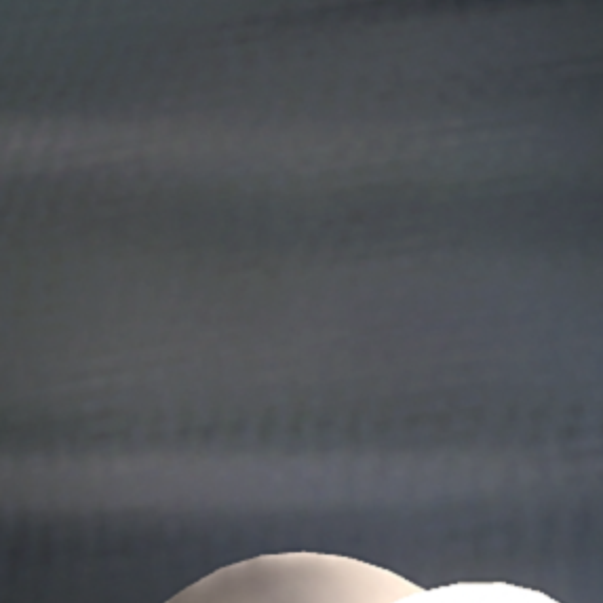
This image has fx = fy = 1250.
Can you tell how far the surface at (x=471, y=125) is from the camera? approximately 255 millimetres
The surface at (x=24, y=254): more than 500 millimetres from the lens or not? no
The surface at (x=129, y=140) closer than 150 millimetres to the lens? no
